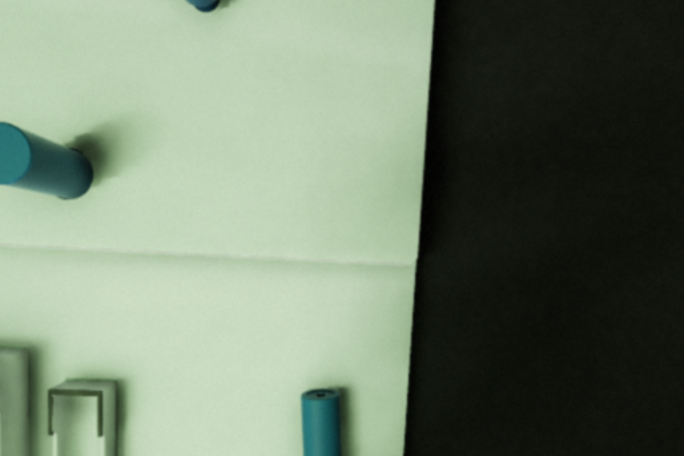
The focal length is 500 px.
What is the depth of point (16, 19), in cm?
16.1
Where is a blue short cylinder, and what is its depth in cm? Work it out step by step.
Position in the image: (11, 168)
Endpoints: (21, 188), (41, 136)
Size in the image = √((41 - 21)² + (188 - 136)²) = 56 px
True size ≈ 1.6 cm
Depth = focal length × true size / size in the image = 500 × 1.6 / 56 = 14.3 cm
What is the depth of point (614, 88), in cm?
19.1
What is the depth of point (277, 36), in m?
0.165
